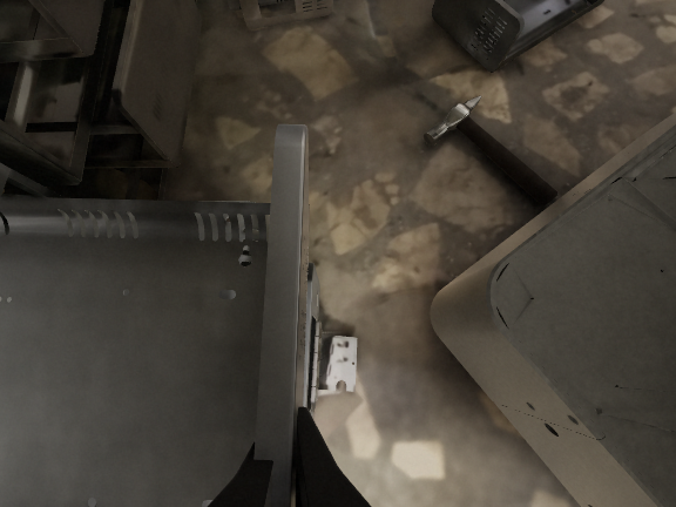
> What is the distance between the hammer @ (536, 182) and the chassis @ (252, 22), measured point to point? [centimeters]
63.8 cm
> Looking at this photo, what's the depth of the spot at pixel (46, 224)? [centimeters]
18.4 cm
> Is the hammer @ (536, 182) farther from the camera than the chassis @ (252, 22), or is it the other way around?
the chassis
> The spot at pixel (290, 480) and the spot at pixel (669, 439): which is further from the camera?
the spot at pixel (669, 439)
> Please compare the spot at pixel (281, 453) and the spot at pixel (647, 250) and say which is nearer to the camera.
the spot at pixel (281, 453)
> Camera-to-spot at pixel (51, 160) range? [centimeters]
33.6 cm
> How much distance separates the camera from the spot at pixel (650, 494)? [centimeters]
28.9 cm
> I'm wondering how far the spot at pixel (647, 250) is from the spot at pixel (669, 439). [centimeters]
15.5 cm
